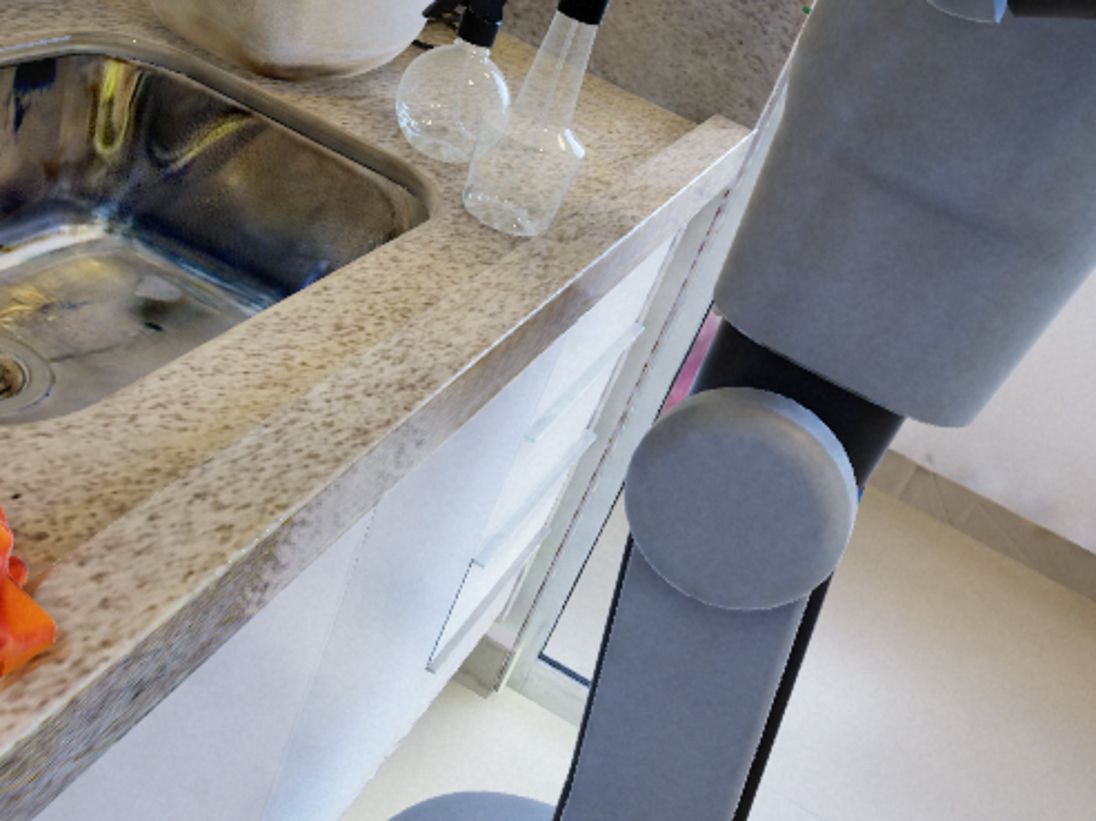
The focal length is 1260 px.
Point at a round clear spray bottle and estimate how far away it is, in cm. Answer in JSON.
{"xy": [439, 114], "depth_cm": 102.4}
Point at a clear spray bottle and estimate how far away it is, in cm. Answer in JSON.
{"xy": [532, 154], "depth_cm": 94.0}
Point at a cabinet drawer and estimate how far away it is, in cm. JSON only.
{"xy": [519, 539], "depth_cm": 155.4}
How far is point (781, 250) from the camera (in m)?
0.744
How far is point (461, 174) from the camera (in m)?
1.059
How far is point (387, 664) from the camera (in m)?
1.182
